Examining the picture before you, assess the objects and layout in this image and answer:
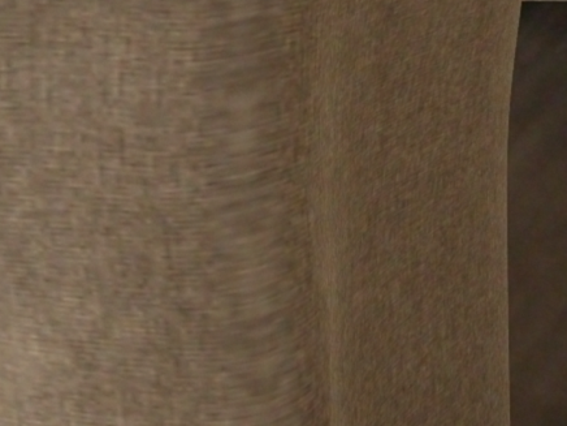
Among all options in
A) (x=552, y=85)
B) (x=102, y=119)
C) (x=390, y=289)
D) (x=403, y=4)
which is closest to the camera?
(x=102, y=119)

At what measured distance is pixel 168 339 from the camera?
111 mm

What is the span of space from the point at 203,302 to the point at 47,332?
0.060ft

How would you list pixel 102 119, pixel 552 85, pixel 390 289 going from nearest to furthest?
pixel 102 119 < pixel 390 289 < pixel 552 85

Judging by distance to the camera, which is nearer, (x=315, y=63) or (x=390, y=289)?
(x=315, y=63)

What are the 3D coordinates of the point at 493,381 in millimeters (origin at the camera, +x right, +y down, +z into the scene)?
(42, 34, 210)

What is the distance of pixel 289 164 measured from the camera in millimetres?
111

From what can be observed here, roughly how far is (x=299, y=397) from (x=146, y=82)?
0.126ft

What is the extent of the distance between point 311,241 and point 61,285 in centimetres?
2.8

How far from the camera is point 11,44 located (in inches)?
4.22

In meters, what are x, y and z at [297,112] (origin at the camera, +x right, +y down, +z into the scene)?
(0.001, -0.011, 0.112)

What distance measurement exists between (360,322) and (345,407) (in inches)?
0.56

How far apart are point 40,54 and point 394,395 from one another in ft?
0.298

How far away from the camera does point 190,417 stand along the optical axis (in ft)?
0.369

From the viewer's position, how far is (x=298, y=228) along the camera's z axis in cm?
11.3

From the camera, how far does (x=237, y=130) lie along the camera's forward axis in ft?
0.349

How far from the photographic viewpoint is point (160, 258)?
108mm

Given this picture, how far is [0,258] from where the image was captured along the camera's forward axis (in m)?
0.112

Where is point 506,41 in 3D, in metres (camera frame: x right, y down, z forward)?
(0.042, -0.032, 0.196)

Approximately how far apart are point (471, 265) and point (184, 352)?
98 mm

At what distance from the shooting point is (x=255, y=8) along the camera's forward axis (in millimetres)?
105

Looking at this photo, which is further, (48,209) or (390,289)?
(390,289)
